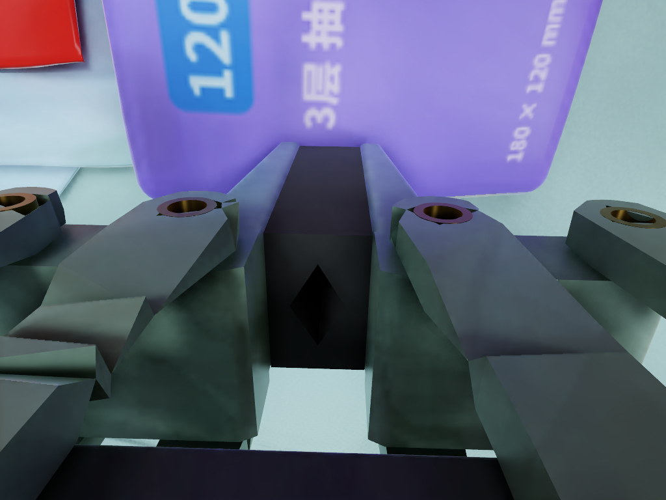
Query: Depth estimate for pixel [426, 4], please. Tell me briefly.
Result: The camera is 9.0 cm from pixel [426, 4].
Query: I need to know whether pixel [519, 16] is less than 2 cm from the hand's fingertips.
Result: nope
Query: Sideways distance, fingertips to pixel [141, 197]? Tell me briefly.
Result: Roughly 8.2 cm left.
Query: How far past the fingertips, in the pointing direction, is pixel [141, 197]? Tell me briefly.
Result: About 7.8 cm.
